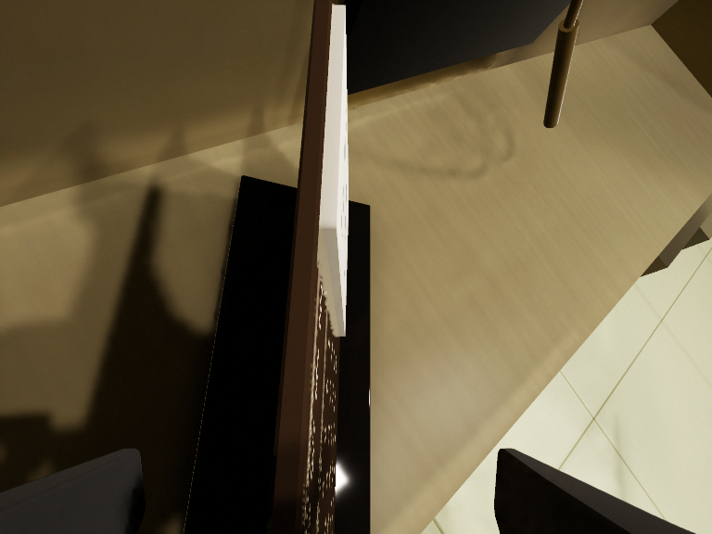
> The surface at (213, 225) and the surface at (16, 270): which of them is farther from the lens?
The surface at (213, 225).
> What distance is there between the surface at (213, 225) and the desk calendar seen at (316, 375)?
15.2 centimeters.
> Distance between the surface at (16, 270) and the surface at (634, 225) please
45.1 centimeters.
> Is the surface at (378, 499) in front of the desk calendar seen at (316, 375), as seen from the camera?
No.
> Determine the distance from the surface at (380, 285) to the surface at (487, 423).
10.0 centimeters.
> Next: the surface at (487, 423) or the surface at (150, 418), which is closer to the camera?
The surface at (150, 418).
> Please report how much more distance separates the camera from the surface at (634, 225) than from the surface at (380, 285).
13.2 centimeters.
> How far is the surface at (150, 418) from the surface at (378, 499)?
11.1 centimeters.
